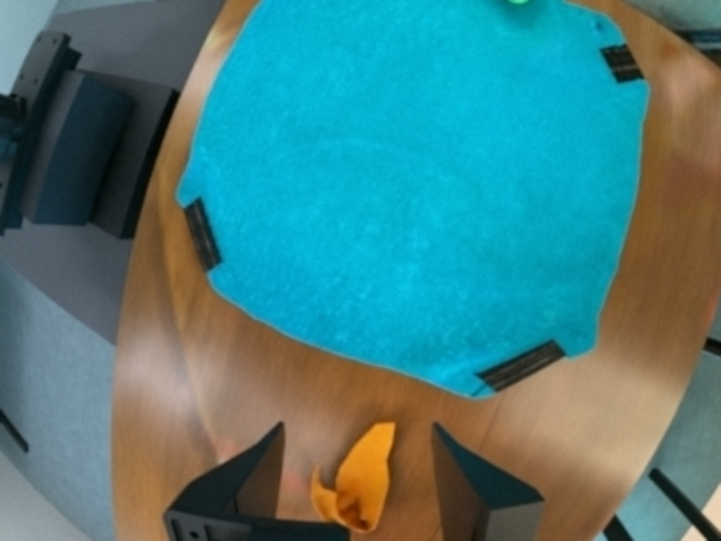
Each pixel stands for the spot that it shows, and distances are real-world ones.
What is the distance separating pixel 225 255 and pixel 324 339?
8.9 cm

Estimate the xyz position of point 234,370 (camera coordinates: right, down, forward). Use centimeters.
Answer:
(-9.2, 7.3, 24.5)

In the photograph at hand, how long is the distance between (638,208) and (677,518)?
179.0cm

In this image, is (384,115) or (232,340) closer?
(384,115)

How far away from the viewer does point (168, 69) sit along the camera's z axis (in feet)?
1.09

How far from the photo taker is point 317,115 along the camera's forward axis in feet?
0.73

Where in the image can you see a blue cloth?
[341, 119]

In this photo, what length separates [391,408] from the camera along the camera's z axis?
0.757ft

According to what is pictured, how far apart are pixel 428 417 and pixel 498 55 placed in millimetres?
252

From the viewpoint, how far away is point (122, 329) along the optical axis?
0.26 meters

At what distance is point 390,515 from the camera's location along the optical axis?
0.24 meters

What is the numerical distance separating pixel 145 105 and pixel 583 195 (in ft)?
1.26

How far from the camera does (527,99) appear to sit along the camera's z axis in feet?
0.67

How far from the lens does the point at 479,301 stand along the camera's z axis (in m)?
0.22

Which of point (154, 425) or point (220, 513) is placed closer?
point (220, 513)

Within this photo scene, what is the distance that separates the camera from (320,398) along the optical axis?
0.24 metres

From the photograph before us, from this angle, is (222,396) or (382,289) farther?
(222,396)

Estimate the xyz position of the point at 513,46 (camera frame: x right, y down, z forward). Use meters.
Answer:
(0.107, -0.156, 0.201)
